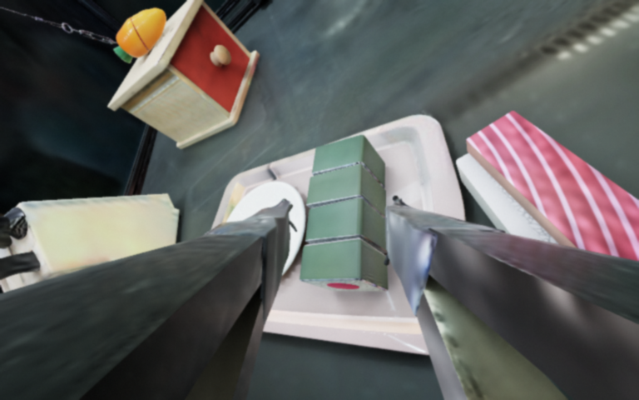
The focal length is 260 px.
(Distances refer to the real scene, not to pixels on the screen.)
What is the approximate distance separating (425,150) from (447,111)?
4.2cm

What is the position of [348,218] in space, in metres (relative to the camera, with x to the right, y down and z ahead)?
(0.016, 0.010, 0.138)

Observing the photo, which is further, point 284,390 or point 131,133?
point 131,133

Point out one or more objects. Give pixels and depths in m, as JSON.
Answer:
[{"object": "orange carrot", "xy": [126, 51], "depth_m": 0.330}, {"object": "black handled knife", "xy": [27, 261], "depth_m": 0.193}, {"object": "wooden box", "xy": [192, 107], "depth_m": 0.346}]

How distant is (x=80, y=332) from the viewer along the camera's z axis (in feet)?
0.067

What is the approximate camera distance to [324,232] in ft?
0.471

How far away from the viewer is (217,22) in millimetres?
363

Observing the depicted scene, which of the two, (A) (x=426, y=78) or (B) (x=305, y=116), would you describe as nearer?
(A) (x=426, y=78)

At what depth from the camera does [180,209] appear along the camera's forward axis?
0.344 m

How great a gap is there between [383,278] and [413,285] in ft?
0.282

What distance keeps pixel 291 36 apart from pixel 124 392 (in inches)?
17.56

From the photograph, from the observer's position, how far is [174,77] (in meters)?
0.303

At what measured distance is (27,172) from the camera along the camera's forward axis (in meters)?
0.361

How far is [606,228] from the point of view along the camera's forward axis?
8.6cm

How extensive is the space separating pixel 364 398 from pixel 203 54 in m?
0.397

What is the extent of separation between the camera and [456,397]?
4.5cm

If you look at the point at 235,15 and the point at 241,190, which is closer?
the point at 241,190

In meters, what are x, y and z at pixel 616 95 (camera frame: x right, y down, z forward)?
(0.149, -0.052, 0.128)
